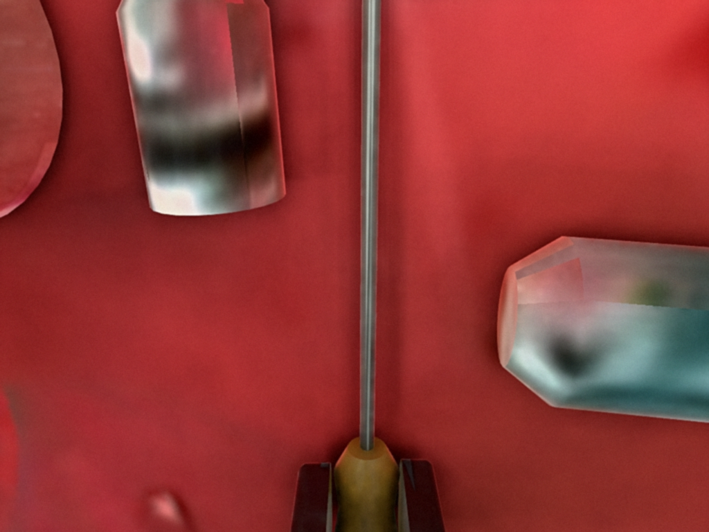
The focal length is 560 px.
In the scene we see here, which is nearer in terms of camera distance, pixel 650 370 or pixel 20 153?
pixel 650 370

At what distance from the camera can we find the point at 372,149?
0.095 m

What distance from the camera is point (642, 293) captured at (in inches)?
3.14

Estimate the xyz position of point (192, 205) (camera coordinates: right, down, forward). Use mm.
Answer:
(-25, -9, 87)

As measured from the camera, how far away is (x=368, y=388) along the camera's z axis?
0.361ft

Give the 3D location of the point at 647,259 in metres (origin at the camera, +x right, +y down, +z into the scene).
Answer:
(0.043, -0.001, 0.083)

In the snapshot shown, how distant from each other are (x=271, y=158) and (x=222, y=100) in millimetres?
12

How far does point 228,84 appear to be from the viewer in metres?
0.082

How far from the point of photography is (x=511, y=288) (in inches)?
3.61

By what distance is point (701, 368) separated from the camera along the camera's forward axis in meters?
0.078

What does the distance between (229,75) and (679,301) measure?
7.2 cm

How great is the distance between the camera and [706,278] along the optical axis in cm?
8.1

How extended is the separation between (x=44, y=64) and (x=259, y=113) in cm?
4.4

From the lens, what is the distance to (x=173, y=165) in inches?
3.35

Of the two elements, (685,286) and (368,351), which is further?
(368,351)

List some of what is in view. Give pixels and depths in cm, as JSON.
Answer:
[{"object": "silver long socket bar", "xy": [195, 71], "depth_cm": 8.0}, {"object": "green handled screwdriver", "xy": [622, 295], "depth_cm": 8.0}, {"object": "small screwdriver", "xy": [367, 464], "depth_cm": 11.2}]

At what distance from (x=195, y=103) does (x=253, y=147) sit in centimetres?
1.1
